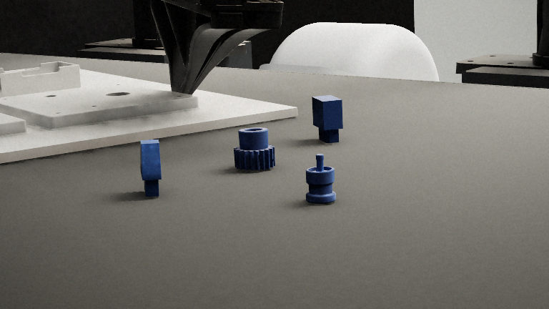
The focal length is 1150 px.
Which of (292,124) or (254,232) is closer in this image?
(254,232)

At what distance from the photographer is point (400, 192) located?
1.806ft

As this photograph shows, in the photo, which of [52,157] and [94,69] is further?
[94,69]

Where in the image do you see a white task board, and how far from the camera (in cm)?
(104, 101), 78.0 cm

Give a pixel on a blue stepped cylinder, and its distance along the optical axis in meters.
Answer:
[320, 183], 0.532 meters

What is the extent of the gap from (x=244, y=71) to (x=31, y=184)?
44.4cm

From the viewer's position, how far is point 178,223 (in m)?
0.511

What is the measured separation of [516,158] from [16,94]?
41.7 cm

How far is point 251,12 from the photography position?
0.731 metres

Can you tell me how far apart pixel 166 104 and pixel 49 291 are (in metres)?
0.358

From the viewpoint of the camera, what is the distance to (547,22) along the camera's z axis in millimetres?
967

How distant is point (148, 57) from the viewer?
4.022 ft

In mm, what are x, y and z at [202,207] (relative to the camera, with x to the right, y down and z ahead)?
(-34, 25, 539)

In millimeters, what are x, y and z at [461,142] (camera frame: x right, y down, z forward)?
(108, -7, 665)

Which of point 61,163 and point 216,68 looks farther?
point 216,68

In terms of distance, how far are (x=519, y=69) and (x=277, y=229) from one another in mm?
541

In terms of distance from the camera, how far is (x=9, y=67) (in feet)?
3.746

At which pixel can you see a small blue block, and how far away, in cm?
(154, 164), 55.9 cm

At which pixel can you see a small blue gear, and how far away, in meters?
(254, 157), 0.610 meters

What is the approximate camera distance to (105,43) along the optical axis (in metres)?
1.337

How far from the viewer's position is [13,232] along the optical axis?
1.670ft
